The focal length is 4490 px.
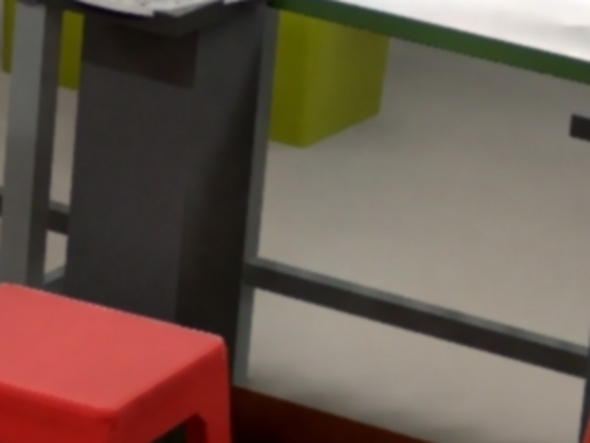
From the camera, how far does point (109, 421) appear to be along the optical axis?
14.315 feet

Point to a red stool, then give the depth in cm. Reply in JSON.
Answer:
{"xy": [136, 379], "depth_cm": 444.5}

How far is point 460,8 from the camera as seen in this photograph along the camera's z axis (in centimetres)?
477.1

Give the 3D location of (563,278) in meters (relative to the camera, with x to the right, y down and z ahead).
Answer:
(0.372, 0.079, 6.225)

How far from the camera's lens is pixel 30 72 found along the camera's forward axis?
5.115 metres

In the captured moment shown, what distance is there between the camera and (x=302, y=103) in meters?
6.651

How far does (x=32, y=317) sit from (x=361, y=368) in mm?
1287

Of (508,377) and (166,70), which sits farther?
(508,377)

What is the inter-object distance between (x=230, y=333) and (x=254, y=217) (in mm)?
791

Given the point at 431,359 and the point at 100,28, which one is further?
the point at 431,359

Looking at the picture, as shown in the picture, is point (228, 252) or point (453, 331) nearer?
point (228, 252)

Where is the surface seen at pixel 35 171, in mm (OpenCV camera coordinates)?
(-298, -57, 5151)

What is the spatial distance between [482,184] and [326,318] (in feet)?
2.200

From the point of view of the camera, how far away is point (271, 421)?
5.604 metres

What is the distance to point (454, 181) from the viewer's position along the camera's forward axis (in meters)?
6.593

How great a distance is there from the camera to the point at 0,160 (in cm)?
649.8

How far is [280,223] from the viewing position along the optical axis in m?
6.343

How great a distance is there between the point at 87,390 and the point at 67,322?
0.189m
